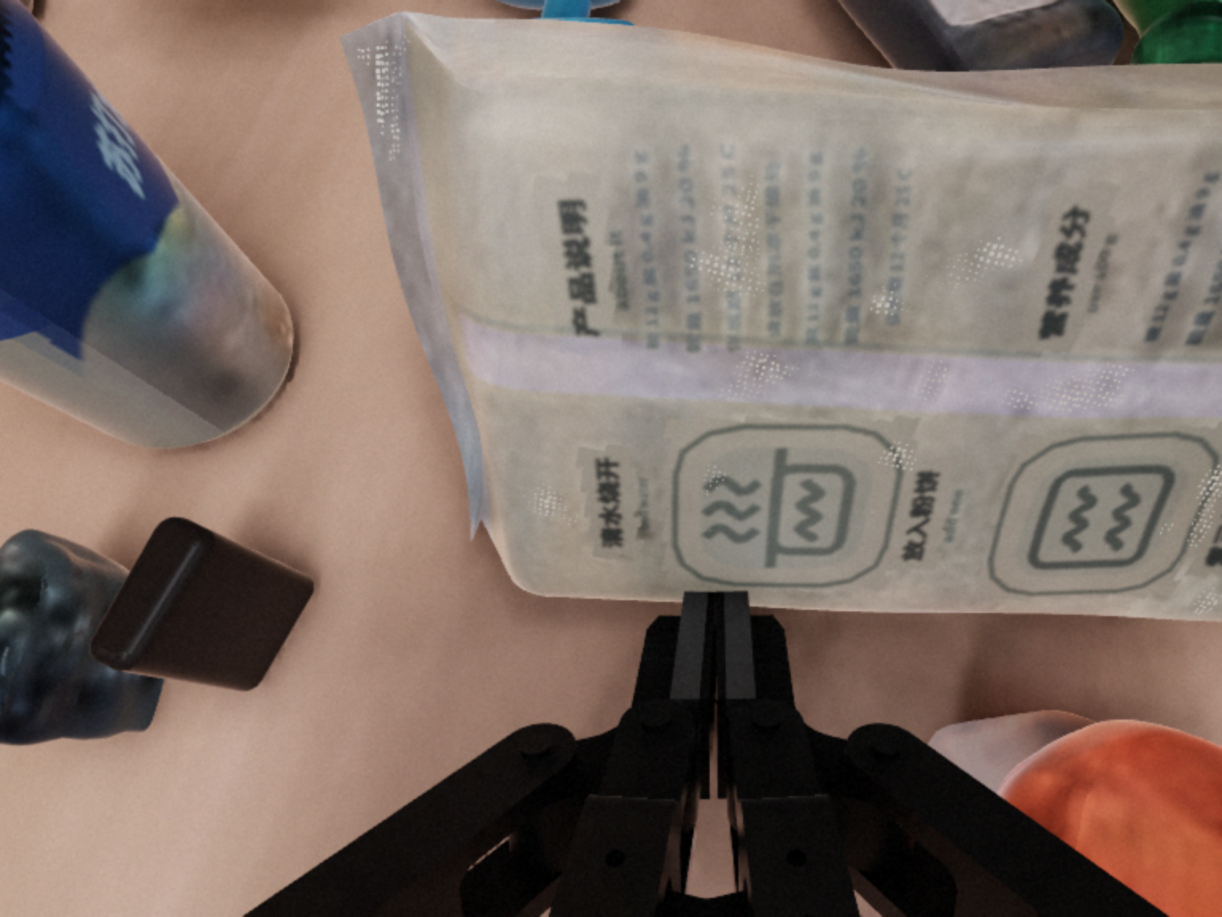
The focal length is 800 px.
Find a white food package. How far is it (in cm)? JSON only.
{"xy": [1127, 322], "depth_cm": 13.2}
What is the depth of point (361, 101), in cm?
14.1
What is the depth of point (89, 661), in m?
0.183
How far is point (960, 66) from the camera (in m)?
0.236
